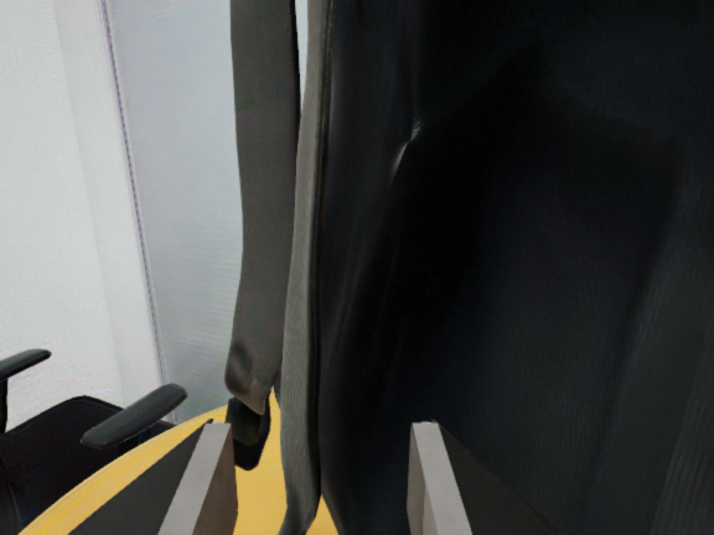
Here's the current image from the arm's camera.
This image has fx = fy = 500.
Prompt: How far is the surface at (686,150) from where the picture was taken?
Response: 12.2 centimeters

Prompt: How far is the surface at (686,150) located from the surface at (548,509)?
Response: 11.0 centimeters

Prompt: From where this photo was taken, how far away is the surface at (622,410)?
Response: 13.5 centimeters

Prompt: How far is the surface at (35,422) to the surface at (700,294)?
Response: 163.9 centimeters

